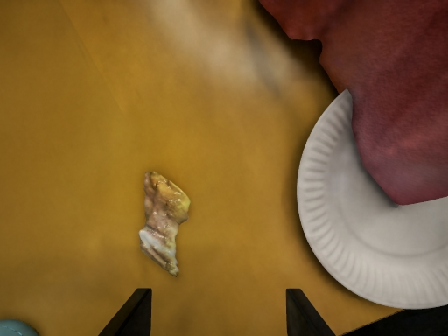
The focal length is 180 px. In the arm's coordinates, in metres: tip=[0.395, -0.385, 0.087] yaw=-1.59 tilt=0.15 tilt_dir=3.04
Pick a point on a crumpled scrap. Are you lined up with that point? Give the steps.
Crumpled scrap: at (172, 202)
Spot straight below the gripper: (222, 230)
Error right in the picture ≈ -0.047 m
Error up in the picture ≈ 0.031 m
Picture right, in the arm's axes = (cos(yaw), sin(yaw)) = (cos(-1.59), sin(-1.59)) = (-0.019, -1.000)
Picture up, in the arm's axes = (-sin(yaw), cos(yaw)) = (1.000, -0.019)
Move = error right × picture right + error up × picture up = -0.047 × (-0.019, -1.000) + 0.031 × (1.000, -0.019) = (0.032, 0.046) m
Target = tip + move = (0.395, -0.385) + (0.032, 0.046) = (0.427, -0.339) m
Length of the move = √(0.032² + 0.046²) = 0.056 m
Lined up (within 0.02 m)? 0.056 ≥ 0.02, so no
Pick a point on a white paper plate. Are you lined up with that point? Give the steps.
White paper plate: at (386, 252)
Spot straight below the gripper: (222, 230)
Error right in the picture ≈ 0.160 m
Error up in the picture ≈ -0.021 m
Picture right, in the arm's axes = (cos(yaw), sin(yaw)) = (cos(-1.59), sin(-1.59)) = (-0.019, -1.000)
Picture up, in the arm's axes = (-sin(yaw), cos(yaw)) = (1.000, -0.019)
Move = error right × picture right + error up × picture up = 0.160 × (-0.019, -1.000) + (-0.021) × (1.000, -0.019) = (-0.024, -0.160) m
Target = tip + move = (0.395, -0.385) + (-0.024, -0.160) = (0.371, -0.545) m
Length of the move = √((-0.024)² + (-0.160)²) = 0.162 m
Lined up (within 0.02 m)? 0.162 ≥ 0.02, so no
